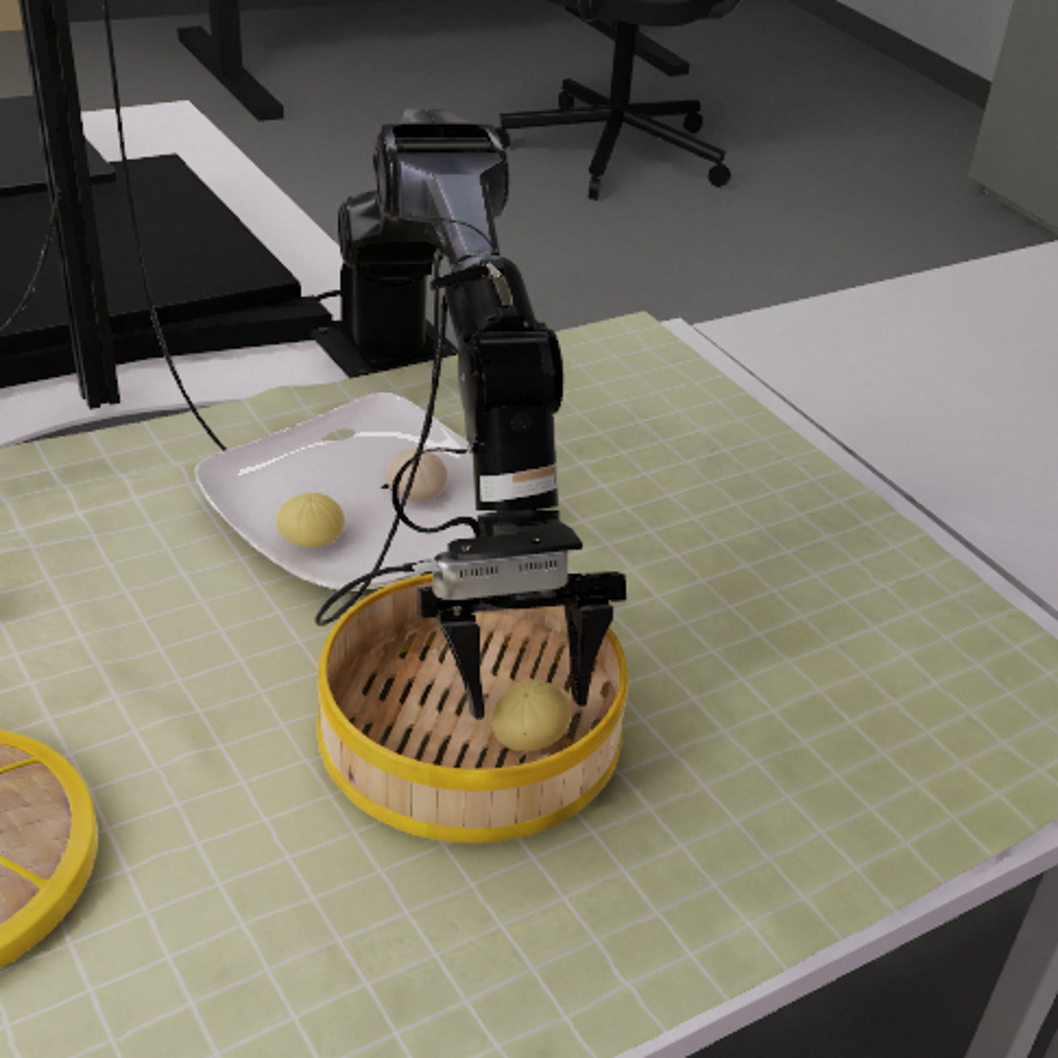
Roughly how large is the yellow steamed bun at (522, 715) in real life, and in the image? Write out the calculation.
Physical size ~ 5.4 cm
Edge pixels: (493, 715), (571, 715)
Size in pixels = 571 - 493 = 78 px
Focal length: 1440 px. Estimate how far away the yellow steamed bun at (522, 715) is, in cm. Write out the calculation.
Depth = focal length * physical size / size in pixels = 1440 * 5.4 / 78 = 99.7 cm
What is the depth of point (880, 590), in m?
1.249
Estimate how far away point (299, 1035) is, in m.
0.848
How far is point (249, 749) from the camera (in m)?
1.024
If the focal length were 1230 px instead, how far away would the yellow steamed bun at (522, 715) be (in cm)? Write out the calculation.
Depth = focal length * physical size / size in pixels = 1230 * 5.4 / 78 = 85.2 cm
